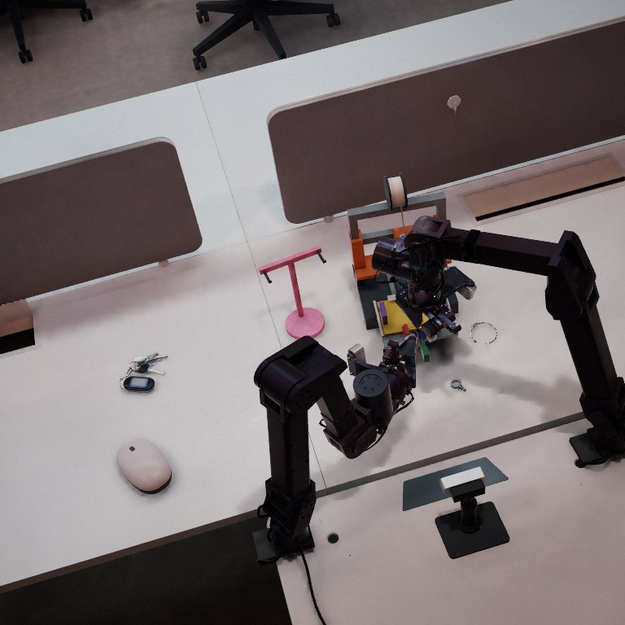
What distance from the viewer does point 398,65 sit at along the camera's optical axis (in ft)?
8.469

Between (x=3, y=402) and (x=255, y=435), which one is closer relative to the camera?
(x=255, y=435)

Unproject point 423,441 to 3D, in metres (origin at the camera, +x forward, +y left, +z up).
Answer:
(1.752, -0.209, -0.243)

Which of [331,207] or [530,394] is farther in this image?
[331,207]

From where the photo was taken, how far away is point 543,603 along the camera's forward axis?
150.9 cm

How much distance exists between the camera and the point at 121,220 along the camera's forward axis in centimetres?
202.7

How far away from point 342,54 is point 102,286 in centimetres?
101.8

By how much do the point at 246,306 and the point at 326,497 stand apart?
1.695ft

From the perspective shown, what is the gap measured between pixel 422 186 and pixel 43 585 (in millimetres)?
1449

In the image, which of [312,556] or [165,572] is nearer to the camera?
[312,556]

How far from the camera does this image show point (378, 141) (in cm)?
205.5

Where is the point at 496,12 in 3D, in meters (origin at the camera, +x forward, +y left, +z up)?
(2.699, -0.532, 0.870)

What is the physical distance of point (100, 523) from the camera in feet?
5.636

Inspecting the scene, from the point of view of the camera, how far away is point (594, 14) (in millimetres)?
2632

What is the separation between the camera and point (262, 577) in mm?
2427

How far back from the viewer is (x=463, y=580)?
5.100 ft

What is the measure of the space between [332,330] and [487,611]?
2.231 feet
